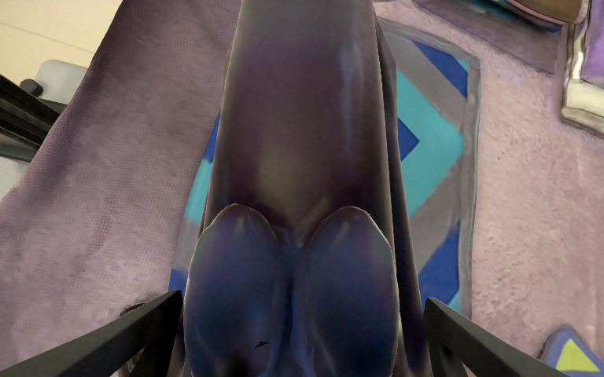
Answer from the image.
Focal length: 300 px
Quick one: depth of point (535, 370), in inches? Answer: Point (535, 370) sits about 2.5 in away.
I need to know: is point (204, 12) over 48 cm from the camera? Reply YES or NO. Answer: NO
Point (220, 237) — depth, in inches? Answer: 1.4 in from the camera.
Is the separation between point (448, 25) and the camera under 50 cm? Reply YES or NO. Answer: YES
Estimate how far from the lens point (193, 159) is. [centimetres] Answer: It's 29.2 cm away.
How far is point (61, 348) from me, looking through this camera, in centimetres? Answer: About 6.7 cm from the camera.
